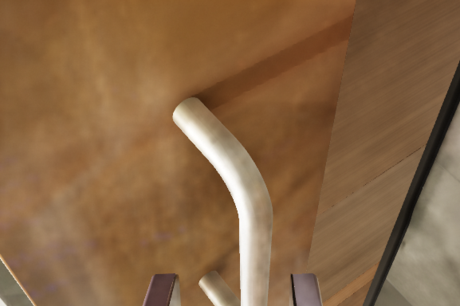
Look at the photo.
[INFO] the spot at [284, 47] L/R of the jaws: Right.
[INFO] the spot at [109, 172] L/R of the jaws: Left.
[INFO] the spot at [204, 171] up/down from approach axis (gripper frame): Move 1 inch up.
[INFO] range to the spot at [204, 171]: 7 inches.
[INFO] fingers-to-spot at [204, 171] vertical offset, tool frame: Up 1 inch.
